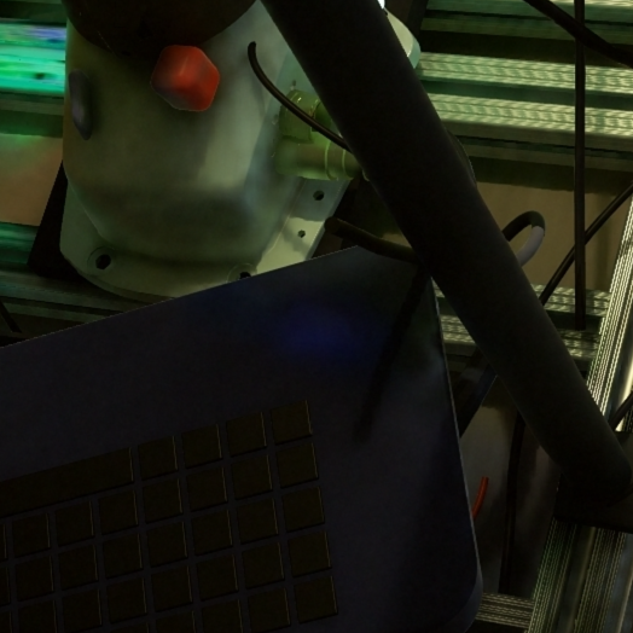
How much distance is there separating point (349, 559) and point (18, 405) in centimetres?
16.7

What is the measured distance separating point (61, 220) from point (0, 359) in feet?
0.760

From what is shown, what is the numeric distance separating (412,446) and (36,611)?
0.536ft

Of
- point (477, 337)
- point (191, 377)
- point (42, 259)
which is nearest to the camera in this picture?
point (477, 337)

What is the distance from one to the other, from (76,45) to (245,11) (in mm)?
93

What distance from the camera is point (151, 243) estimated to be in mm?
1111

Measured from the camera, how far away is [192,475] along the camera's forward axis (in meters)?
0.885

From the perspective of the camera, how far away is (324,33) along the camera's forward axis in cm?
66.4

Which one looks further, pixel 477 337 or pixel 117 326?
pixel 117 326

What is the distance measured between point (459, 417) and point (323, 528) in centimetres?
16.1

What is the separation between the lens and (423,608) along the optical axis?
0.831m

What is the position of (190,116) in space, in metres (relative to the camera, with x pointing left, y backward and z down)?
(0.060, -1.063, -0.095)

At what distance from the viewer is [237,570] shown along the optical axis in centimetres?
86.2

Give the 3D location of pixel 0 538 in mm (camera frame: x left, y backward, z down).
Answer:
(128, -901, 90)

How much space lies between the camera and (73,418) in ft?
3.006

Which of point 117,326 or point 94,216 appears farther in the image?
point 94,216

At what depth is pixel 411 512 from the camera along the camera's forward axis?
2.786 ft

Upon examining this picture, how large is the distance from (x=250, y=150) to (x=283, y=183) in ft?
0.130

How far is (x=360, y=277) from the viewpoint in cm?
90.2

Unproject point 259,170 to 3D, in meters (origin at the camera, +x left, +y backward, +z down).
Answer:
(0.028, -1.079, -0.070)

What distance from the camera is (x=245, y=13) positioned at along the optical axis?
3.462 feet

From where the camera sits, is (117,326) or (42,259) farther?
(42,259)

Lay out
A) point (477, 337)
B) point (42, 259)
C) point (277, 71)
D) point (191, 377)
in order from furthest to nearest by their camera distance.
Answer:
point (42, 259) > point (277, 71) > point (191, 377) > point (477, 337)
